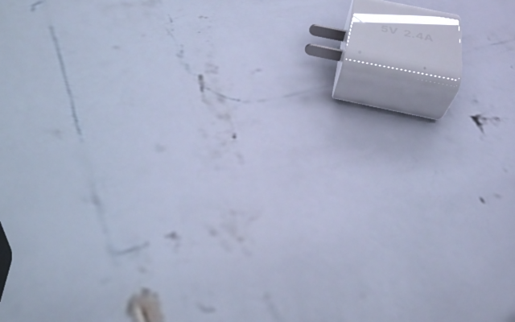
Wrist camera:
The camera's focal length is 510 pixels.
Operator: if the hand moves 7.4 cm straight ahead, does it still fall short of the white usb wall charger at 422,68
True or false?
Robot: true
Operator: Check whether the end effector's approach axis comes within 4.3 cm of the point at 69,21. True or false?
Robot: false
Operator: Check whether the point at 51,200 sits less than 30 cm away from the jaw tips. True or false?
Robot: true
Operator: What is the current distance between the fingertips and the point at 219,270 (cm)?
Robot: 9.4 cm
Operator: For alignment with the white usb wall charger at 422,68, is a rightward move of the end effector required? True or false?
Robot: true
Operator: How far forward must the end effector still travel before its fingertips draw level with the point at 69,21 (cm)?
Robot: 17.4 cm
